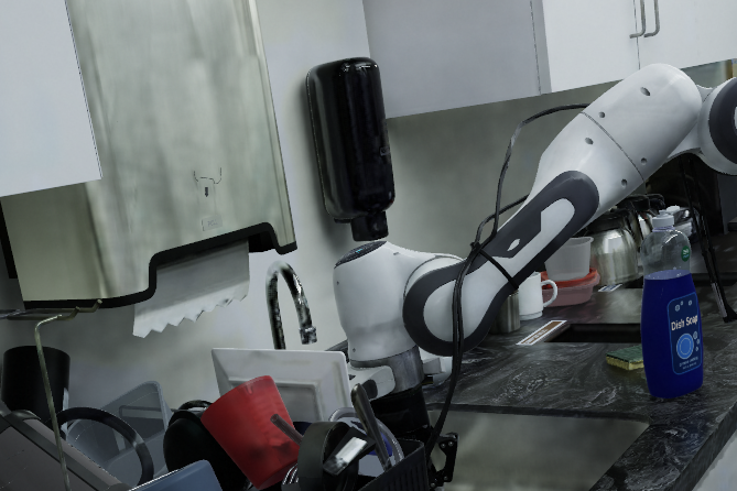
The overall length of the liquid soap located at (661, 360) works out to 0.8 feet.
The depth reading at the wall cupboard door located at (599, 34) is 5.6 feet.
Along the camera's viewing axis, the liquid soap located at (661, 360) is 4.6 feet out.
